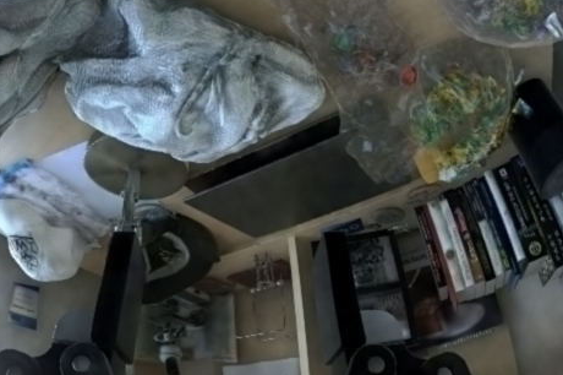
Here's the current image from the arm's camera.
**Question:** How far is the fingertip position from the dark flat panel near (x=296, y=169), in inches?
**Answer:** Around 17.5 in

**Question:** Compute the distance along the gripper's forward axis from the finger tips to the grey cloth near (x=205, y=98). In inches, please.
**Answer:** Around 9.5 in

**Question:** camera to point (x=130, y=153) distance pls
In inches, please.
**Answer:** Around 20.9 in

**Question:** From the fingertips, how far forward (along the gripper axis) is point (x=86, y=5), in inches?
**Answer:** Around 12.4 in

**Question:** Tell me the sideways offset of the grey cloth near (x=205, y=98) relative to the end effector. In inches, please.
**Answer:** Left: 1.0 in

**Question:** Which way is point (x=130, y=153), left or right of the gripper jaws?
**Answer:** Left

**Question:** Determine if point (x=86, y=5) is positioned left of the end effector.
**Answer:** Yep

